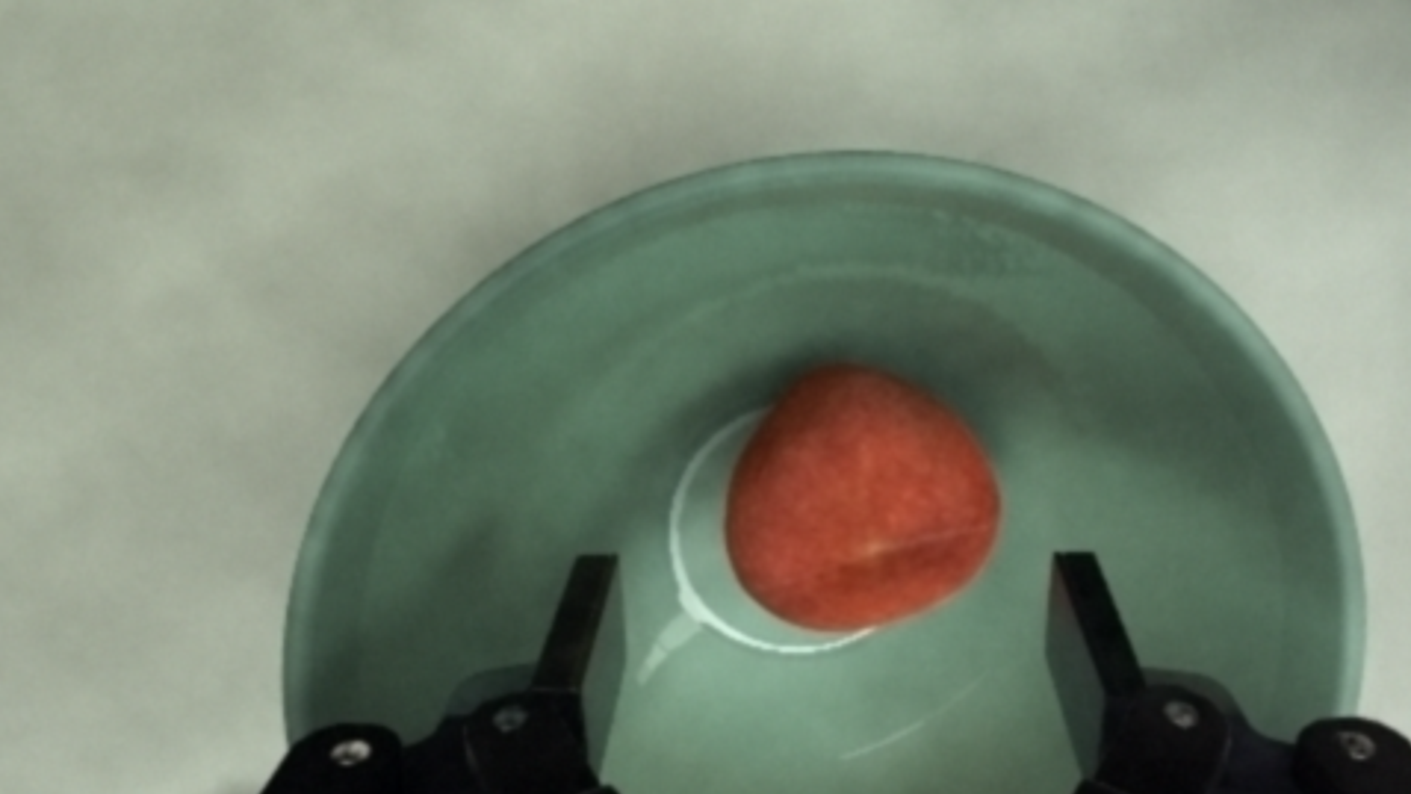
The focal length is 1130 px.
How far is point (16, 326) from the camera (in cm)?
23.3
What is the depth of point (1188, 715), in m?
0.142
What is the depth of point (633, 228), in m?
0.155
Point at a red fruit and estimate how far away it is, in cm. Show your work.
Pixel: (860, 485)
Edges: (782, 619), (938, 401)
Size in the image = sqrt((938 - 782)**2 + (619 - 401)**2) = 268 px
True size ~ 5.1 cm
Depth = focal length * true size / size in the image = 1130 * 5.1 / 268 = 21.5 cm
